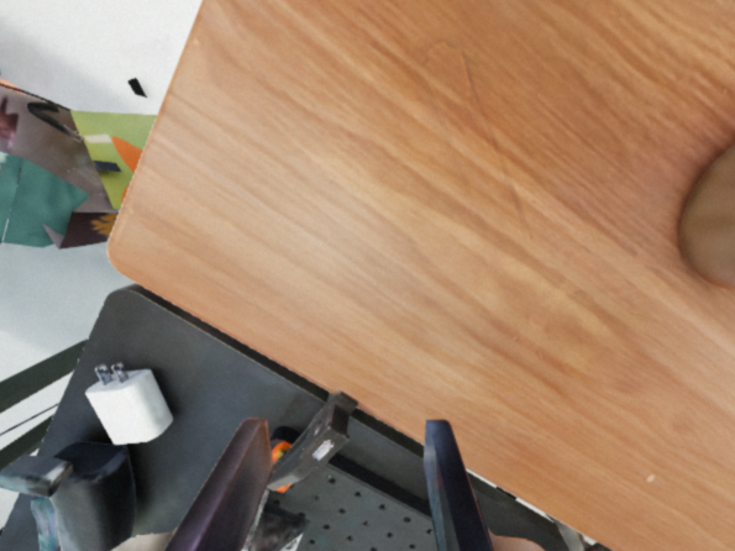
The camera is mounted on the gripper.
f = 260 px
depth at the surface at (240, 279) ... 17 cm
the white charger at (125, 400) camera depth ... 19 cm
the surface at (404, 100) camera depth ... 13 cm
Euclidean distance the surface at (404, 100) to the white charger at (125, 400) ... 27 cm
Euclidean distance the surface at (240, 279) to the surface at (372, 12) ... 16 cm
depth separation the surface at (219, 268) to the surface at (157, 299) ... 3 cm
